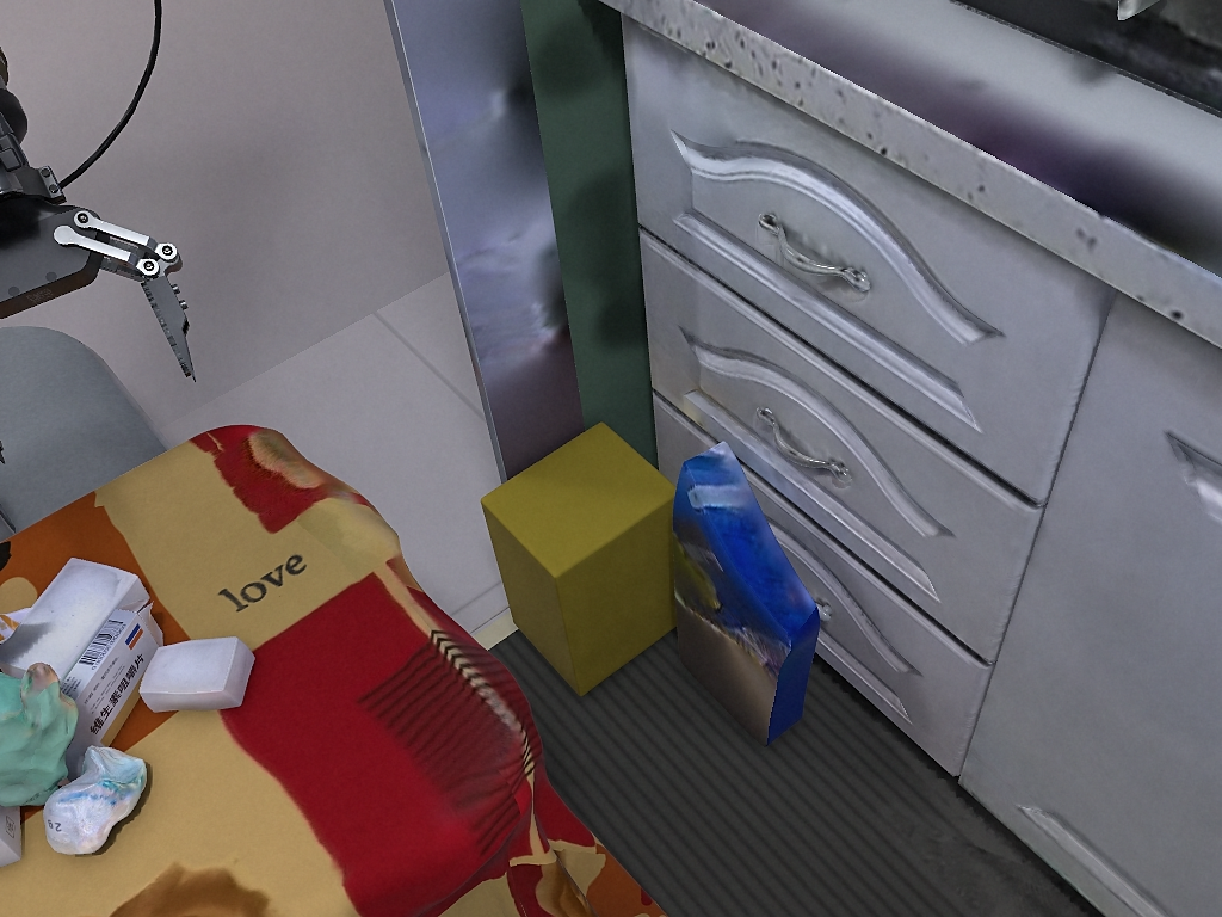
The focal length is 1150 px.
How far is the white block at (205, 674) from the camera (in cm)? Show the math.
Physical size ≈ 6.8 cm
Edge pixels: (142, 679), (250, 671)
Apparent size = √((250 - 142)² + (679 - 671)²) = 108 px
Distance from the camera = focal length × physical size / apparent size = 1150 × 6.8 / 108 = 72.4 cm
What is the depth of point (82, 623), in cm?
79.2
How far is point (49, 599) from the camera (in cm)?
80.8
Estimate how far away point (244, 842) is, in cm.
71.1
